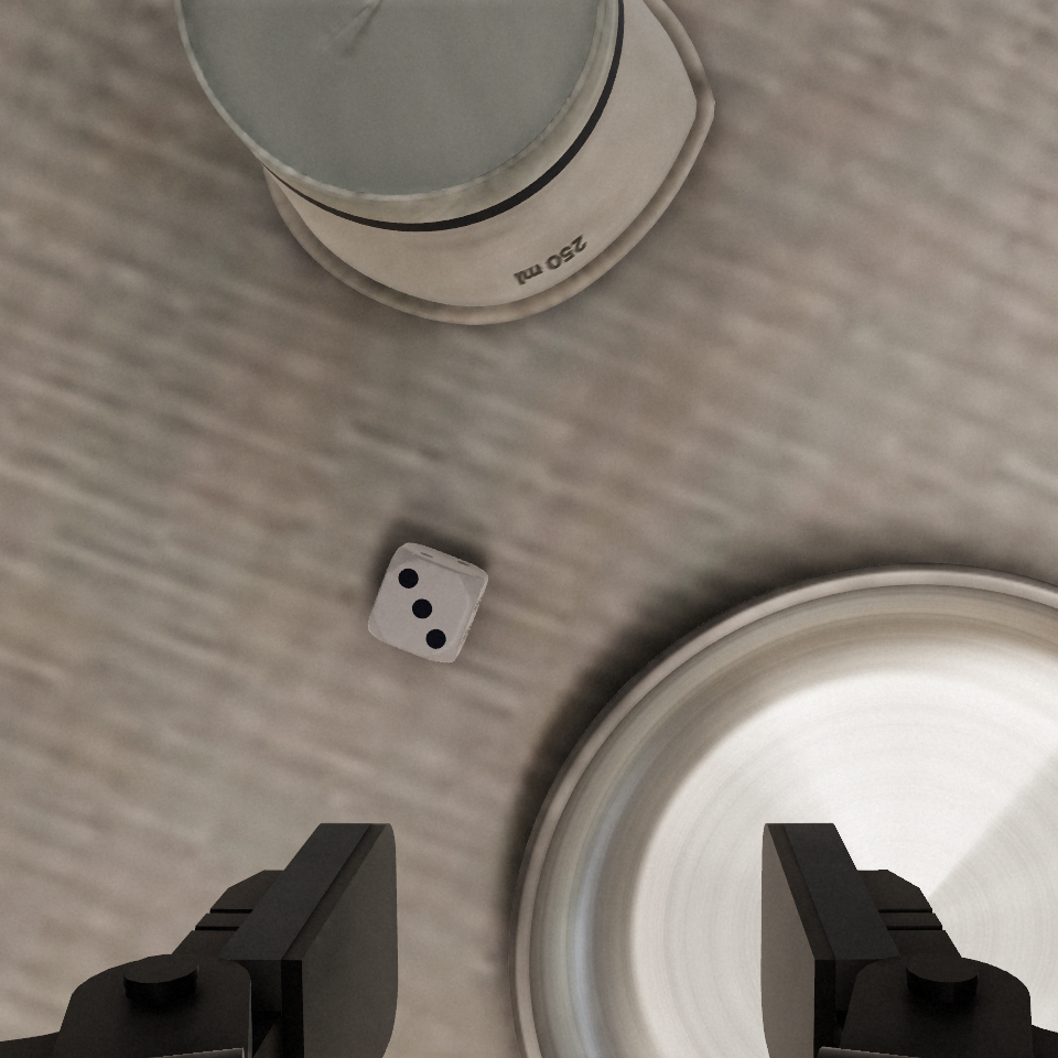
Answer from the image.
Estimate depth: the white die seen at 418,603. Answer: 23.9 centimetres
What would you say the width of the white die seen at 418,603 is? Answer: 1.6 centimetres
